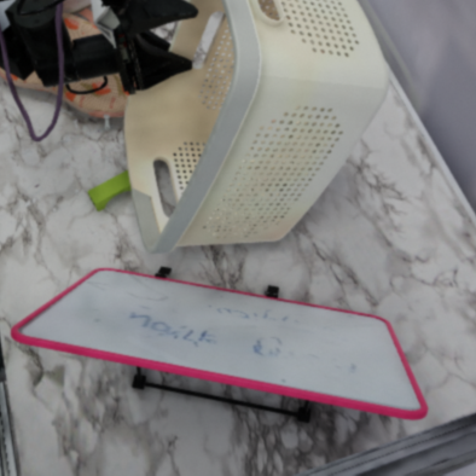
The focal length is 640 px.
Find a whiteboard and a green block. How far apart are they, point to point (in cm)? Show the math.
Whiteboard: pixel (363, 377), depth ≈ 64.4 cm
Green block: pixel (116, 186), depth ≈ 98.2 cm
Gap across the image ≈ 35.3 cm
Depth gap = 98.2 − 64.4 = 33.8 cm
Straight-line distance = √(gap across the image² + depth gap²) = √(35.3² + 33.8²) = 48.9 cm
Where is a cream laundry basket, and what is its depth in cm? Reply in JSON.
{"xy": [318, 76], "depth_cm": 66.0}
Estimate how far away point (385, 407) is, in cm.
57.6
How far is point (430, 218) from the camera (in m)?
0.967
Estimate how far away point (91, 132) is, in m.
1.064
